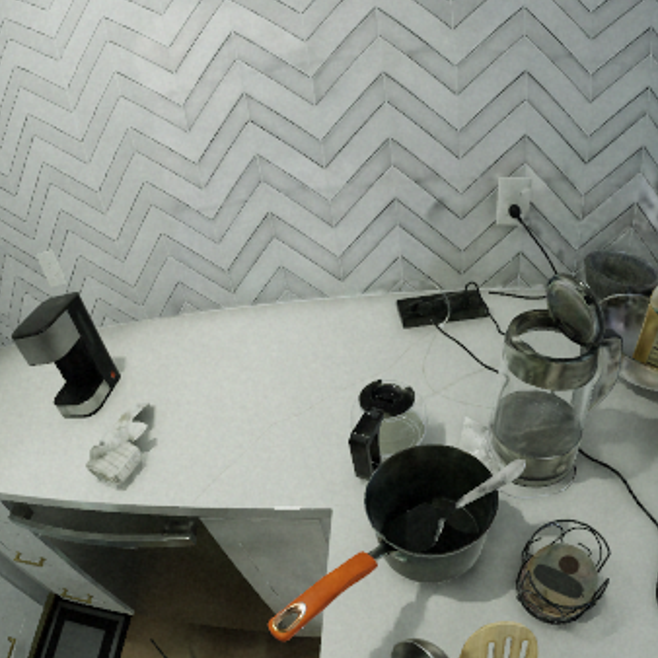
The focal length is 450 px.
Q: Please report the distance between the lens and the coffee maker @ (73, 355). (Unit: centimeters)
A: Around 101.1cm.
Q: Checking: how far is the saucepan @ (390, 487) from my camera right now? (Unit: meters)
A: That's 0.588m.
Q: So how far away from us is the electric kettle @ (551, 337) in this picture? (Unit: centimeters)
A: It's about 61.0cm away.
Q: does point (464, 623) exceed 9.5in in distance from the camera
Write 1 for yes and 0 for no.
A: 1
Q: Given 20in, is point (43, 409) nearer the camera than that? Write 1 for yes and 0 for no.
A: 0
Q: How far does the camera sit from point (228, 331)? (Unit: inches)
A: It's about 44.5in away.
